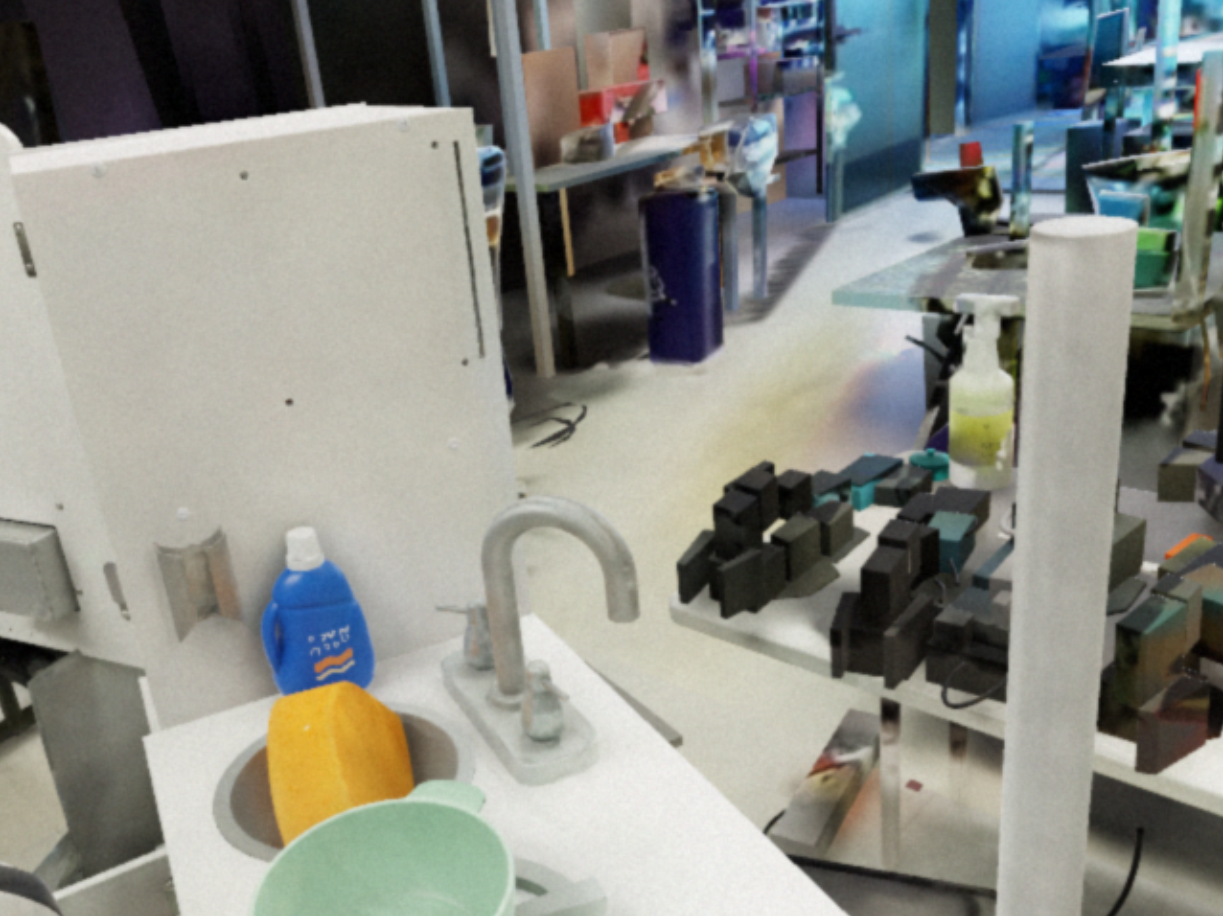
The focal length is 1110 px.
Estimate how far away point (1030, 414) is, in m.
0.304
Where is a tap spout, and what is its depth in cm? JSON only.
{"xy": [604, 535], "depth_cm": 64.9}
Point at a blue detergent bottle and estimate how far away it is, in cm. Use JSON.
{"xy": [328, 614], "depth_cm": 75.4}
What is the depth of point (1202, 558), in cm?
119.3
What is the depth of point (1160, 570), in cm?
125.4
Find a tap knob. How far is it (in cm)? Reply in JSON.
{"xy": [539, 711], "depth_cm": 67.4}
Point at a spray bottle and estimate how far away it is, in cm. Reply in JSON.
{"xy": [974, 418], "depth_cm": 153.3}
